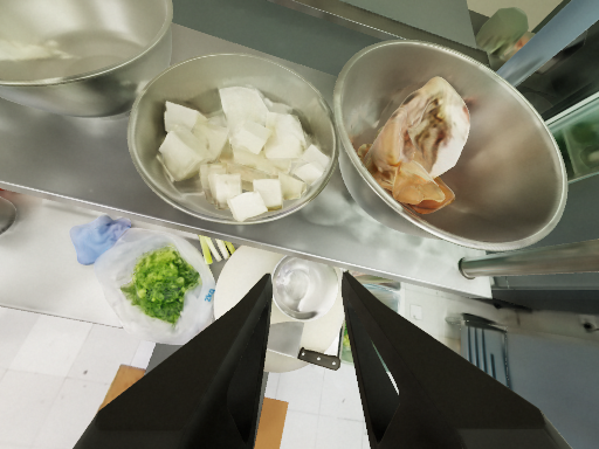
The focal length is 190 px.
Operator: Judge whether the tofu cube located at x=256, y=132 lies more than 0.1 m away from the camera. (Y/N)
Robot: Y
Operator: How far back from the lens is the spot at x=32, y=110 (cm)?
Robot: 21.9
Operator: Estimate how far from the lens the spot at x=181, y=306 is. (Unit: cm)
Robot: 57.2
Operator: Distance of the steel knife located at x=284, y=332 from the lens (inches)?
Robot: 20.0
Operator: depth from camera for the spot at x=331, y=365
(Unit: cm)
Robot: 48.5
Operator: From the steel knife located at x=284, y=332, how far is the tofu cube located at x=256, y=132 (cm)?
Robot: 49.6
